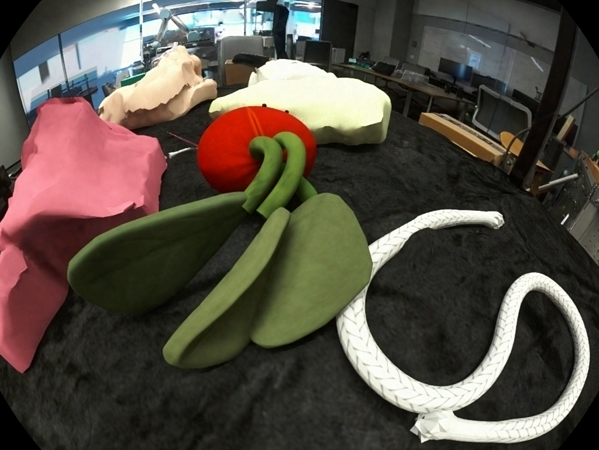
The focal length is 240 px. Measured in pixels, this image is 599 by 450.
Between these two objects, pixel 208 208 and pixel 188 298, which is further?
pixel 188 298

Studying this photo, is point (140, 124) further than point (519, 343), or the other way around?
point (140, 124)

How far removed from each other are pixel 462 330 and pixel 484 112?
1667 millimetres

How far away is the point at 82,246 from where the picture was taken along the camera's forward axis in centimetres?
10.6

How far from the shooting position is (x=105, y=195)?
0.105 meters

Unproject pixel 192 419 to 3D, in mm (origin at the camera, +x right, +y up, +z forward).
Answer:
(-42, -76, 64)

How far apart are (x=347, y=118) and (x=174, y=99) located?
271 millimetres

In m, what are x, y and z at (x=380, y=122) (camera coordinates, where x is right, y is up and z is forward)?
(0.084, 0.105, 0.218)

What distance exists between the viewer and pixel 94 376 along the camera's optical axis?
65 millimetres

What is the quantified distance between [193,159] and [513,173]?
383mm

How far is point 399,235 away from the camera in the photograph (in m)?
0.131

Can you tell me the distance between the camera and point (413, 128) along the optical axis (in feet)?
1.079

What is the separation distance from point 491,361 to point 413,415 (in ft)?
0.154

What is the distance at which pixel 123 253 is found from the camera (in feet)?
0.229

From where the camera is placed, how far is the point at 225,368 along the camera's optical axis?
0.084 m

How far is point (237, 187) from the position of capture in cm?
12.4

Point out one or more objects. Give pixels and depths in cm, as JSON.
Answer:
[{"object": "peach cloth", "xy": [161, 84], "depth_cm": 26.8}, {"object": "white rope", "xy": [358, 350], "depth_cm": 8.4}]
